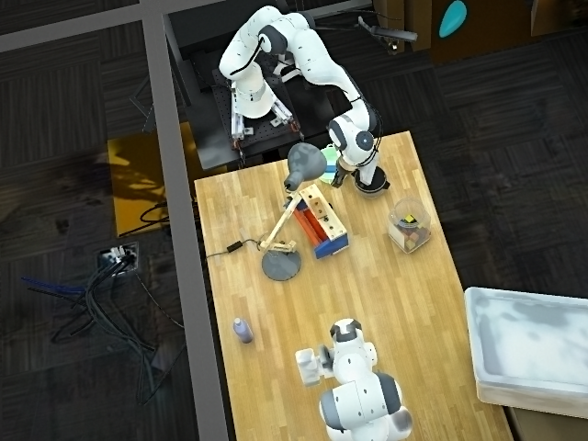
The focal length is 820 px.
Query: Which is further off, the spot at (151, 417) or the desk lamp at (301, 164)?
Result: the spot at (151, 417)
Query: How much depth separates the spot at (527, 360) from the spot at (394, 83) in feet? No need to be exact.
Result: 6 ft
Query: Distance from camera to the spot at (587, 279): does it exceed 20 ft? Return a boolean.
Result: false
Query: Could you estimate how far the spot at (441, 297) is from the camera in feet? No need to be exact.
Result: 10 ft
